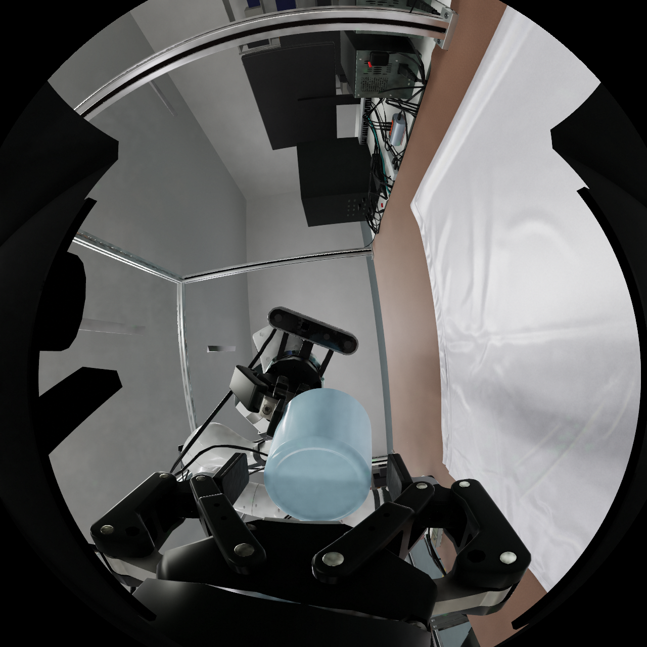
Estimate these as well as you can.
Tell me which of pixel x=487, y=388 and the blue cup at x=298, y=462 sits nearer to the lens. blue cup at x=298, y=462
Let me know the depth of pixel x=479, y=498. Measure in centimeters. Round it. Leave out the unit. 7
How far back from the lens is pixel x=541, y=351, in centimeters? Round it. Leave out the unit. 22
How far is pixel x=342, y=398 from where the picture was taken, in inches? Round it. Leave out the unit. 7
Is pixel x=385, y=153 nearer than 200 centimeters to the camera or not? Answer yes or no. Yes
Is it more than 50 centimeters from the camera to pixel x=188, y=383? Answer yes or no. Yes
